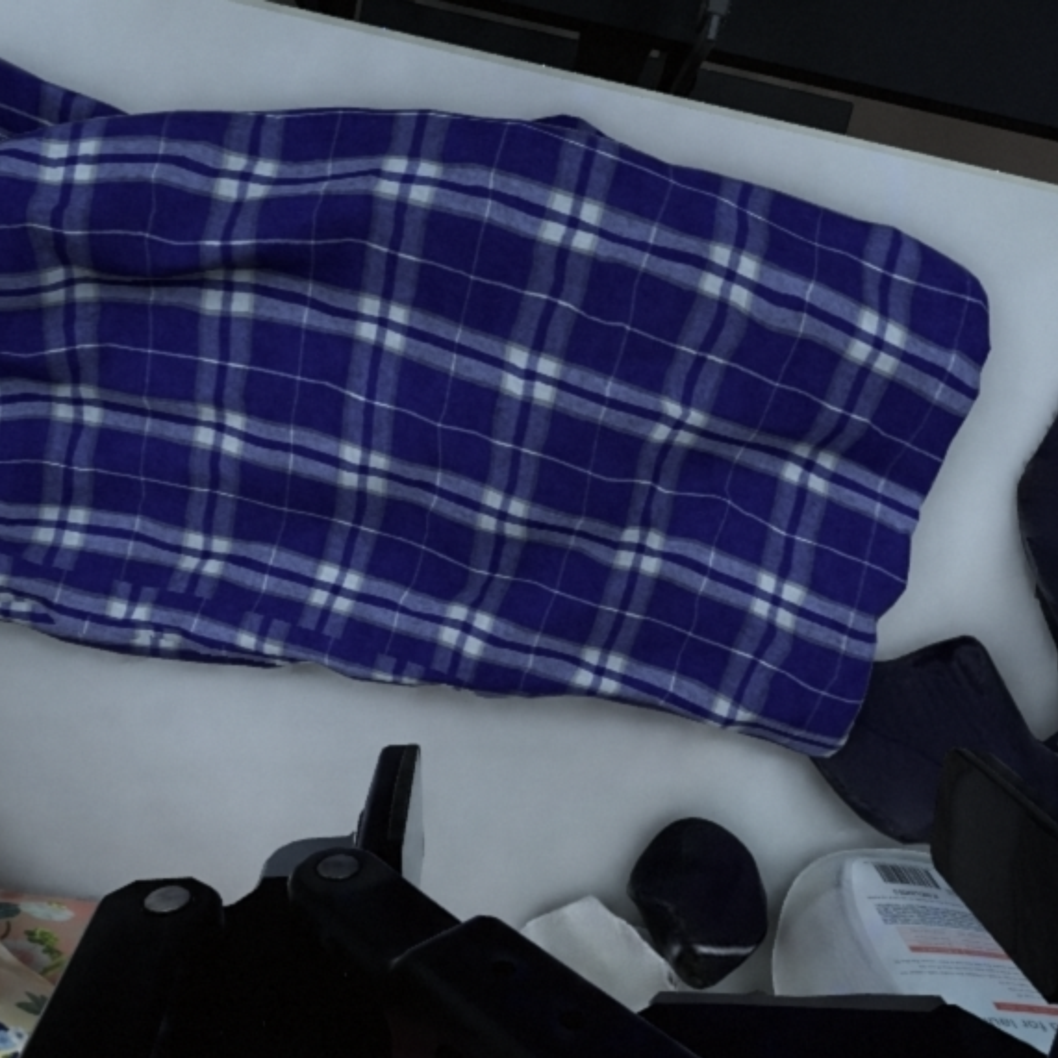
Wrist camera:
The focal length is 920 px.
The black sock seen at <675, 877> has a width of 2.8 inches.
Measured from the camera, the blue plaid garment seen at <642, 473> is 17.6 inches away.
